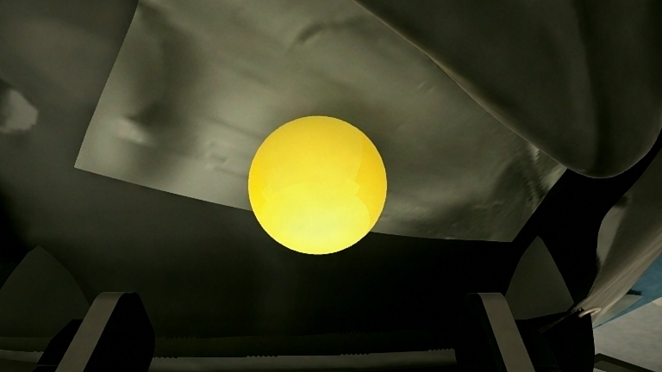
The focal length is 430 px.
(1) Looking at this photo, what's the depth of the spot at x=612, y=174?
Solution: ~0.134 metres.
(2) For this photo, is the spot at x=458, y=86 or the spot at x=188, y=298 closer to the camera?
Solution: The spot at x=458, y=86.
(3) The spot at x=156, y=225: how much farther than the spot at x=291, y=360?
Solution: ~0.045 metres.
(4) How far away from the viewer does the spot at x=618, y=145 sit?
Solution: ~0.127 metres.
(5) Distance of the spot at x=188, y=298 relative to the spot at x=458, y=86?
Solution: ~0.201 metres.
